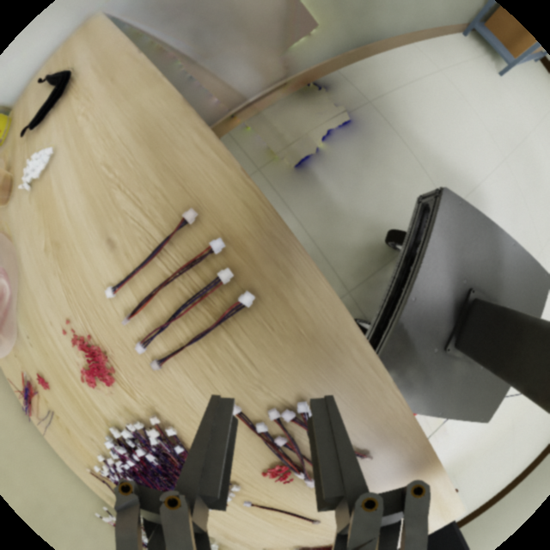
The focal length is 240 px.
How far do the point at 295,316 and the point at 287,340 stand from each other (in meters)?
0.021

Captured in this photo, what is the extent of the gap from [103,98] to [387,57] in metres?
1.325

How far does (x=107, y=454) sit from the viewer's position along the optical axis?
230mm

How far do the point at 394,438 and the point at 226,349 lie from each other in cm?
20.2

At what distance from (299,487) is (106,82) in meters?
0.542

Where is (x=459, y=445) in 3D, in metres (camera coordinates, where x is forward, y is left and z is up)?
(0.970, -1.202, -1.112)

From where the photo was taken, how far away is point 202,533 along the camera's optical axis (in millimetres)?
56

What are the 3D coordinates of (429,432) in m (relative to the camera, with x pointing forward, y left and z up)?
(0.969, -0.871, -0.890)

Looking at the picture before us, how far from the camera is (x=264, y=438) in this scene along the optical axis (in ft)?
0.649

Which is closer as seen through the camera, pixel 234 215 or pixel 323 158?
pixel 234 215

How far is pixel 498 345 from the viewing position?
0.334 m

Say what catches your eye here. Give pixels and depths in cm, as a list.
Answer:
- wire assembly (213, 244): 18.2 cm

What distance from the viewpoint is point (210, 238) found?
0.610 feet

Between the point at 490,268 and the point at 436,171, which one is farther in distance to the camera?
the point at 436,171

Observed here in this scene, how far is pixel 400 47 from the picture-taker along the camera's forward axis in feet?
2.494

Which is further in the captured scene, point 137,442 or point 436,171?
point 436,171

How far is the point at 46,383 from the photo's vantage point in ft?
0.727

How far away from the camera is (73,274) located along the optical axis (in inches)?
7.87
